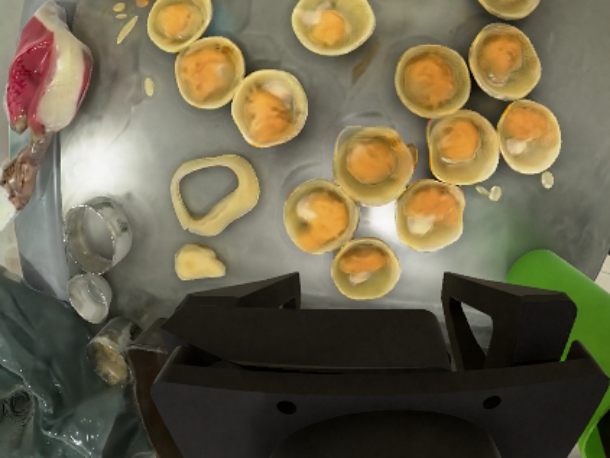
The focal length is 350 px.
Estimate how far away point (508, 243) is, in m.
0.273
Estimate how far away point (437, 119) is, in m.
0.217
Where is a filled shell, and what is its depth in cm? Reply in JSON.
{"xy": [440, 214], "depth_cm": 24.6}
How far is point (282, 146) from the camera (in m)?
0.244
